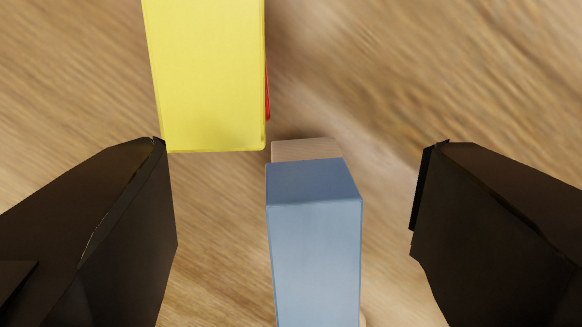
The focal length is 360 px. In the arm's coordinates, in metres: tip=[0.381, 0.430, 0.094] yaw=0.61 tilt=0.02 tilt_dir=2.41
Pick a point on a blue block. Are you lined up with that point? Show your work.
Blue block: pixel (305, 250)
Going straight down, the gripper lands at: (278, 87)
Error right in the image: about 0.007 m
Error up in the image: about -0.039 m
Image right, in the arm's axes = (cos(yaw), sin(yaw)) = (cos(0.61), sin(0.61)) = (0.820, 0.573)
Image up, in the arm's axes = (-sin(yaw), cos(yaw)) = (-0.573, 0.820)
Move = error right * image right + error up * image up = 0.007 * (0.820, 0.573) + (-0.039) * (-0.573, 0.820) = (0.028, -0.028) m
Target = tip + move = (0.381, 0.430) + (0.028, -0.028) = (0.409, 0.402) m
Length of the move = sqrt(0.028^2 + (-0.028)^2) = 0.040 m
Lined up (within 0.02 m)? 0.040 >= 0.02, so no
